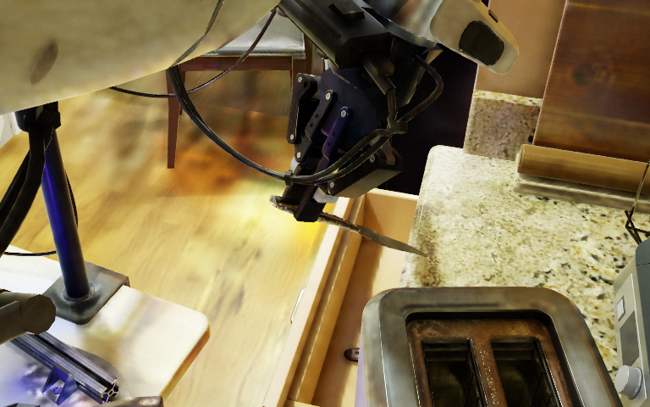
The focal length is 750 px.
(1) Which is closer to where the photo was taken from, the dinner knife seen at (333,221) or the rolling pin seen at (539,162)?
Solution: the dinner knife
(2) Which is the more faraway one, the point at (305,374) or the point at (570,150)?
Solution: the point at (570,150)
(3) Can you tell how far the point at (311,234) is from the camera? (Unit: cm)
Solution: 235.0 centimeters
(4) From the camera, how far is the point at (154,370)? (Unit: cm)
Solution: 83.6 centimeters
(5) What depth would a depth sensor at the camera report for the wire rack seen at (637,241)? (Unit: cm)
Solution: 96.8 centimeters
